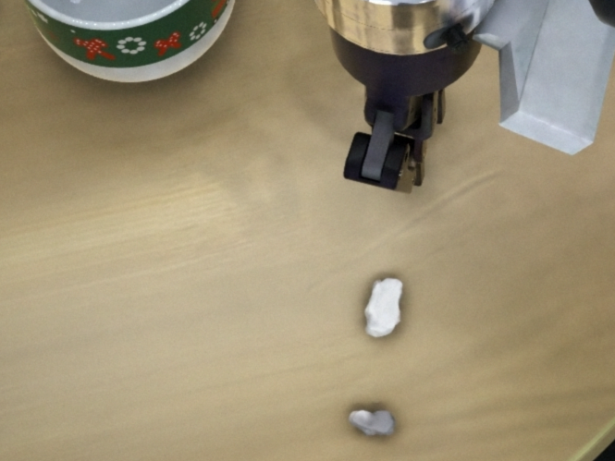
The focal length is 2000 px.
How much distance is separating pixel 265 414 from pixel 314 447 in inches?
1.23

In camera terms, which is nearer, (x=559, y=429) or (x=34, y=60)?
(x=559, y=429)

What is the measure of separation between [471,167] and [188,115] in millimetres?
159

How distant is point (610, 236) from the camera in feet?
3.46

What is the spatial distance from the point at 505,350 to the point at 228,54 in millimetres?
232

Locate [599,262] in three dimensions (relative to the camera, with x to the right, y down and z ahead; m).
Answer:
(0.153, 0.017, 1.048)

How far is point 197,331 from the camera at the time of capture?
105.2 centimetres

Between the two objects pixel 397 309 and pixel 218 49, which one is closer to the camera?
pixel 397 309

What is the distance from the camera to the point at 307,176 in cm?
108.3

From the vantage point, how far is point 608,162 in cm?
107.1

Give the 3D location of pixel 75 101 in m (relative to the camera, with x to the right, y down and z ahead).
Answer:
(-0.129, -0.072, 1.115)

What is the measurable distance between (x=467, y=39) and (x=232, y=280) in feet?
0.78

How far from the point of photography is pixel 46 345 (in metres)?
1.06

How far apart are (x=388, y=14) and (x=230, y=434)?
0.882 feet

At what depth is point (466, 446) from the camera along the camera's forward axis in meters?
1.01

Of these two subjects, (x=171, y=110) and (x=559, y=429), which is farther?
(x=171, y=110)

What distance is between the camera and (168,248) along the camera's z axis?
3.520ft

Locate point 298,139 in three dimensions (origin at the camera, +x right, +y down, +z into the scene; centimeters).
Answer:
(-0.5, -5.0, 109.3)

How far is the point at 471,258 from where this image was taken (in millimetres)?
1055

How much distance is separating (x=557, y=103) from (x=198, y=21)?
0.814 ft

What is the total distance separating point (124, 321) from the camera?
1.06 metres
